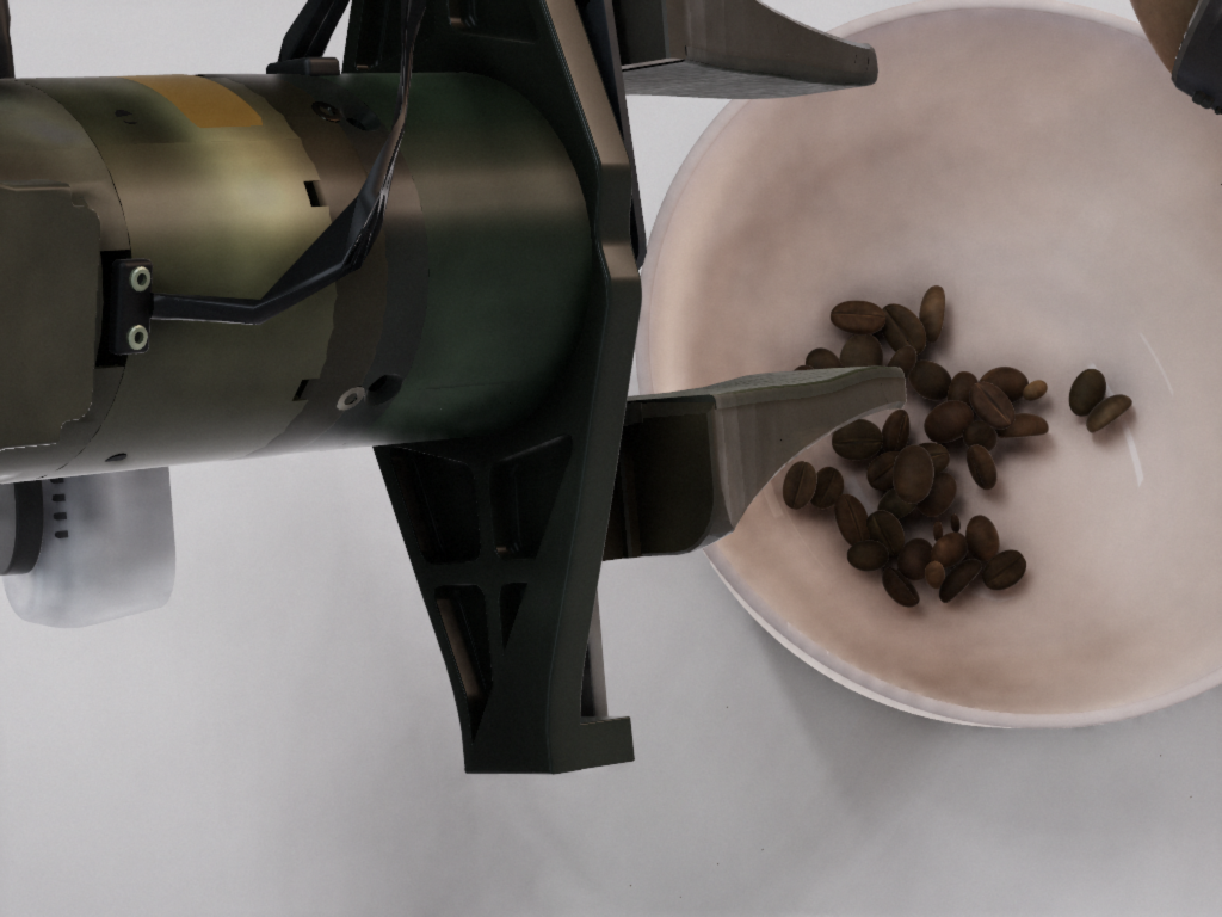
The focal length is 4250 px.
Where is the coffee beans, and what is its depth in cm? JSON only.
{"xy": [865, 344], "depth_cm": 87.2}
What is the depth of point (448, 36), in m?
0.66
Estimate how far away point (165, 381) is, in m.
0.59
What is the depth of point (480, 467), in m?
0.67
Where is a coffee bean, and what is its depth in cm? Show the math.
Pixel: (1003, 416)
Endpoints: (972, 386), (1011, 424)
Size in pixels = √((1011 − 972)² + (424 − 386)²) = 54 px
Physical size ≈ 1.1 cm
Distance = focal length × physical size / size in pixels = 4250 × 1.1 / 54 = 86.6 cm
